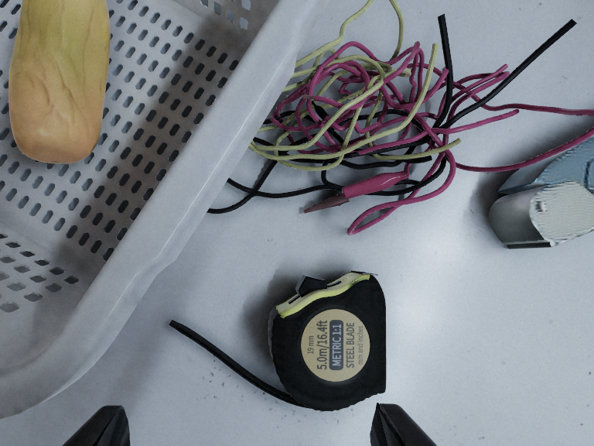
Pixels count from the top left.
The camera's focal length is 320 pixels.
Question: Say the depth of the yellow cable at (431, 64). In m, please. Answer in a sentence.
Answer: The yellow cable at (431, 64) is at a depth of 0.180 m.

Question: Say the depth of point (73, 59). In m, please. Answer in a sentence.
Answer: Point (73, 59) is at a depth of 0.176 m.

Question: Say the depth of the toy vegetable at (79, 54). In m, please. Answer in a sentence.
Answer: The toy vegetable at (79, 54) is at a depth of 0.180 m.

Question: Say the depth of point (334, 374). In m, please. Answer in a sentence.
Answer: Point (334, 374) is at a depth of 0.187 m.

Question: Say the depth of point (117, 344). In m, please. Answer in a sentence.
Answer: Point (117, 344) is at a depth of 0.205 m.

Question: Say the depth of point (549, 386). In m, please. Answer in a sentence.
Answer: Point (549, 386) is at a depth of 0.241 m.

